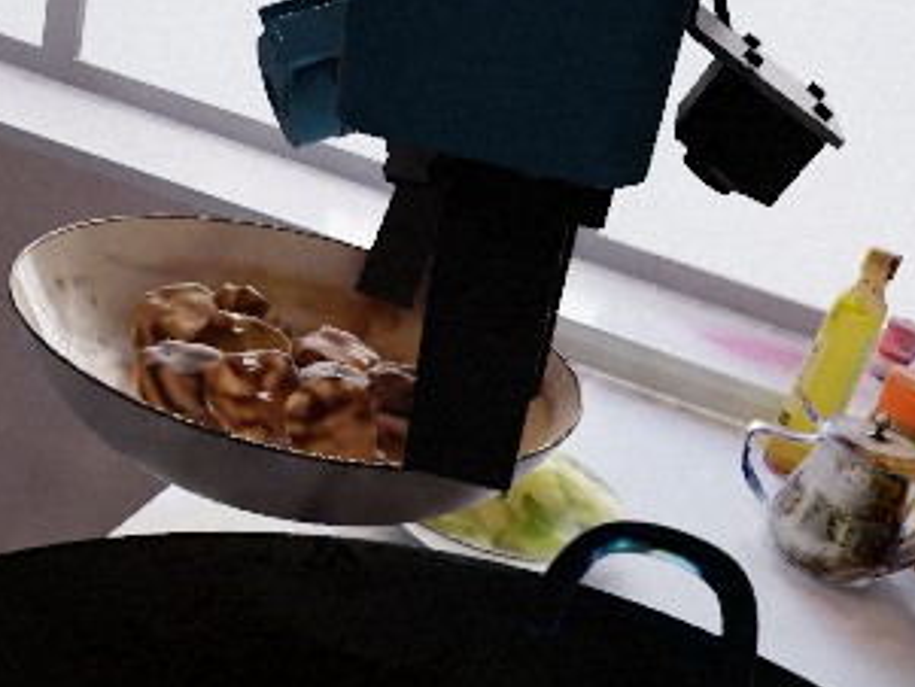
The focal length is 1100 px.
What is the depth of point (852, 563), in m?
0.802
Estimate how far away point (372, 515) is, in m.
0.308
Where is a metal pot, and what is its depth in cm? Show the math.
Location: (837, 521)
Edge pixels: (788, 562), (900, 434)
Size in pixels = √((900 - 788)² + (562 - 434)²) = 170 px
Real size ≈ 12.6 cm
Depth = focal length × real size / size in pixels = 1100 × 12.6 / 170 = 81.5 cm
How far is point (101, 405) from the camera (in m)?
0.292
